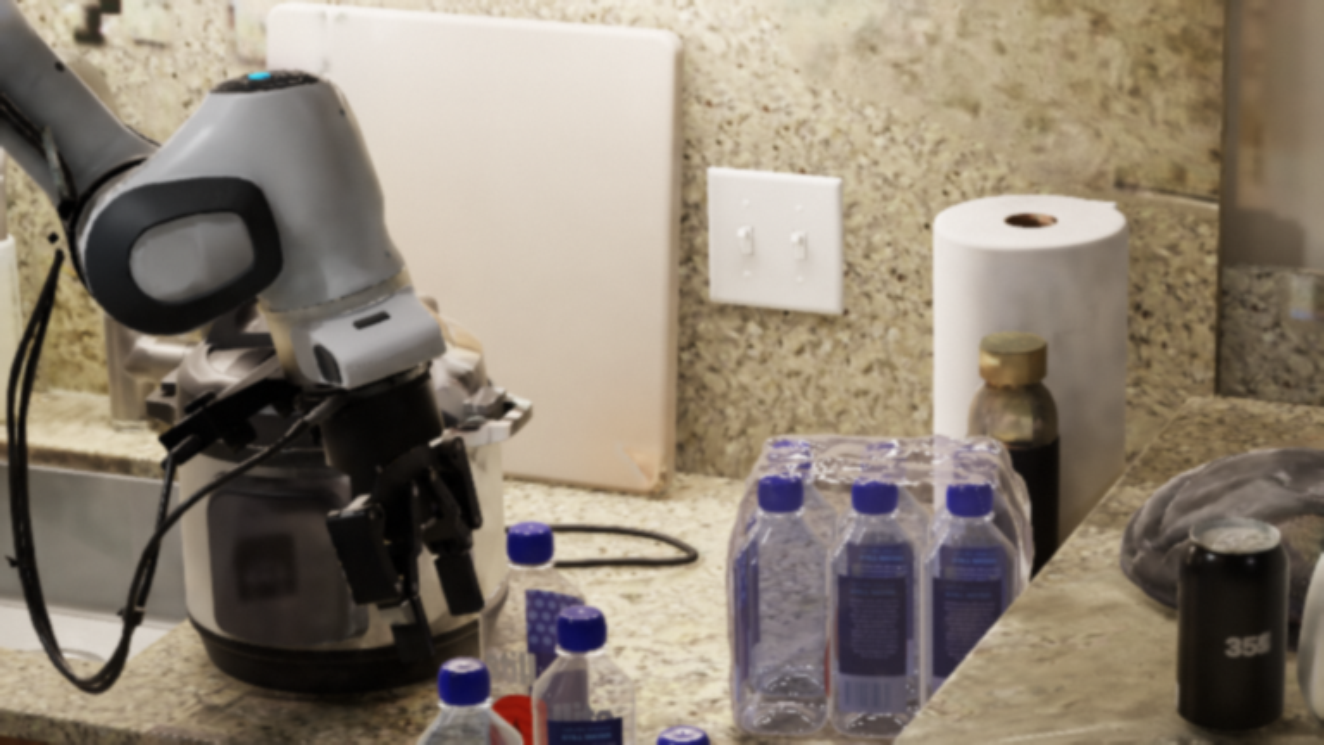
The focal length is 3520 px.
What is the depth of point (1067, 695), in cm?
220.5
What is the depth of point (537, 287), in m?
2.889
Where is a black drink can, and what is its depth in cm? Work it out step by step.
Position in the image: (1216, 613)
Endpoints: (1229, 735), (1235, 517)
Size in pixels = √((1235 - 1229)² + (735 - 517)²) = 218 px
Real size ≈ 13.3 cm
Distance = focal length · real size / size in pixels = 3520 · 13.3 / 218 = 214.8 cm
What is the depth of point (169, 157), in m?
2.007
